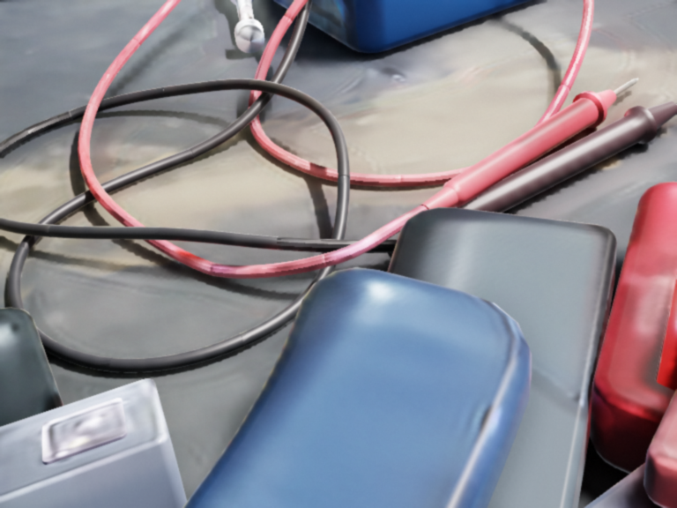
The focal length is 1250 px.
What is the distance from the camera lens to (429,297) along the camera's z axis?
29.5cm

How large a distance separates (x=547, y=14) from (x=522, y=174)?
0.429 feet

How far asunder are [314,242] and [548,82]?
0.132m

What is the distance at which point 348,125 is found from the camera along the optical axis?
43.3 cm

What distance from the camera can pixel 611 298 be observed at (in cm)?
33.8

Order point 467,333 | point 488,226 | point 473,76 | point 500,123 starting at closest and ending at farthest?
point 467,333, point 488,226, point 500,123, point 473,76

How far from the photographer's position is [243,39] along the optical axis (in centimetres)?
47.6

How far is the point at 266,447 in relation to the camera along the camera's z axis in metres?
0.261

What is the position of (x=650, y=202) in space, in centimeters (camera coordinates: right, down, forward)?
(8.5, -1.4, 34.2)

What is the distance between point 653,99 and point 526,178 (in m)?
0.078

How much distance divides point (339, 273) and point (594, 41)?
20.7 centimetres

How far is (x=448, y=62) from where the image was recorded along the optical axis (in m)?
0.465

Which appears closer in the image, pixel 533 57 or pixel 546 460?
pixel 546 460

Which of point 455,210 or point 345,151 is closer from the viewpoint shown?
point 455,210

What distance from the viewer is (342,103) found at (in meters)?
0.446

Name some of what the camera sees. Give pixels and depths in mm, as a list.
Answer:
- red lead probe [481,174]: 374 mm
- black lead probe [533,179]: 381 mm

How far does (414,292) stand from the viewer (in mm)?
297

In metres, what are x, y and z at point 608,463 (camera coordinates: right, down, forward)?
(0.063, 0.049, 0.294)
